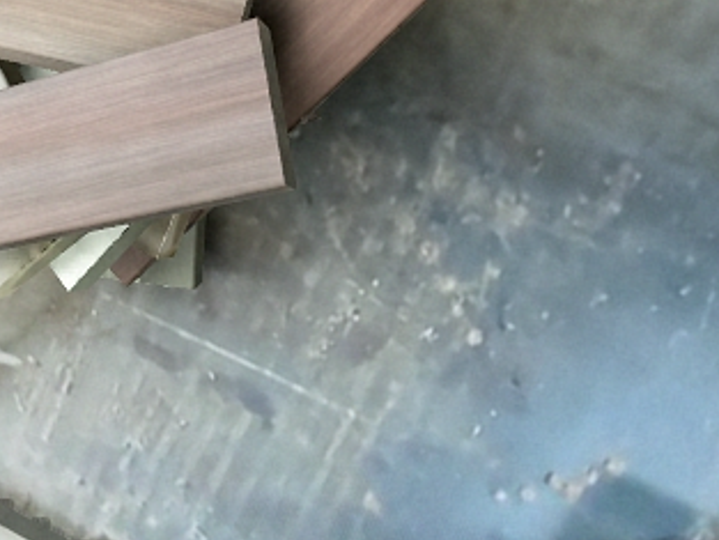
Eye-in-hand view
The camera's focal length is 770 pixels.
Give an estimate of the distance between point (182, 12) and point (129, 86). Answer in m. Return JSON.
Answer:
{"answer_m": 0.035}
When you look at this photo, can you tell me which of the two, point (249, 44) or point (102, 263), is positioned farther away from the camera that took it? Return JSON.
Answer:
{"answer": "point (102, 263)"}
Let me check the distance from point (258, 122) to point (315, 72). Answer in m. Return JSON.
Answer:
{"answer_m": 0.058}
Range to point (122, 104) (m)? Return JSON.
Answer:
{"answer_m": 0.210}
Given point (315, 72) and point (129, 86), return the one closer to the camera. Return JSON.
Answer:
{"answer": "point (129, 86)"}
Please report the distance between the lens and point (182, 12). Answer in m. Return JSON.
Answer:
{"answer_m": 0.229}
